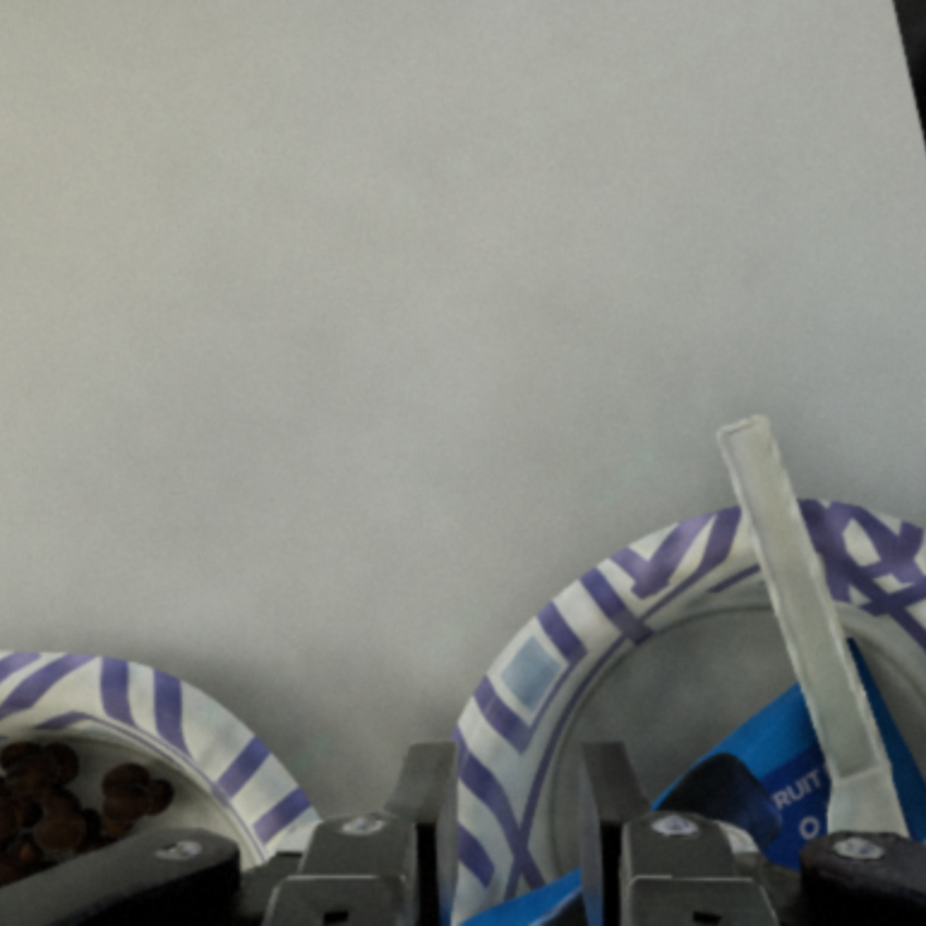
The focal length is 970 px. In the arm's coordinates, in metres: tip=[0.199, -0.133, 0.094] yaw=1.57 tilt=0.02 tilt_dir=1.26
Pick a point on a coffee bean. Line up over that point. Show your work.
Coffee bean: at (51, 766)
Spot straight below the gripper: (510, 737)
Error right in the image ≈ -0.101 m
Error up in the image ≈ -0.012 m
Image right, in the arm's axes = (cos(yaw), sin(yaw)) = (cos(1.57), sin(1.57)) = (0.001, 1.000)
Image up, in the arm's axes = (-sin(yaw), cos(yaw)) = (-1.000, 0.001)
Move = error right · image right + error up · image up = -0.101 · (0.001, 1.000) + (-0.012) · (-1.000, 0.001) = (0.012, -0.101) m
Target = tip + move = (0.199, -0.133) + (0.012, -0.101) = (0.211, -0.234) m
Length of the move = √(0.012² + (-0.101)²) = 0.102 m
Already lined up (within 0.02 m)? 0.102 ≥ 0.02, so no
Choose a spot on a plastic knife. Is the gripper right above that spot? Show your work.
Plastic knife: at (833, 704)
Spot straight below the gripper: (510, 737)
Error right in the image ≈ 0.066 m
Error up in the image ≈ 0.005 m
Image right, in the arm's axes = (cos(yaw), sin(yaw)) = (cos(1.57), sin(1.57)) = (0.001, 1.000)
Image up, in the arm's axes = (-sin(yaw), cos(yaw)) = (-1.000, 0.001)
Move = error right · image right + error up · image up = 0.066 · (0.001, 1.000) + 0.005 · (-1.000, 0.001) = (-0.005, 0.066) m
Target = tip + move = (0.199, -0.133) + (-0.005, 0.066) = (0.194, -0.067) m
Length of the move = √((-0.005)² + 0.066²) = 0.066 m
Lined up (within 0.02 m)? 0.066 ≥ 0.02, so no
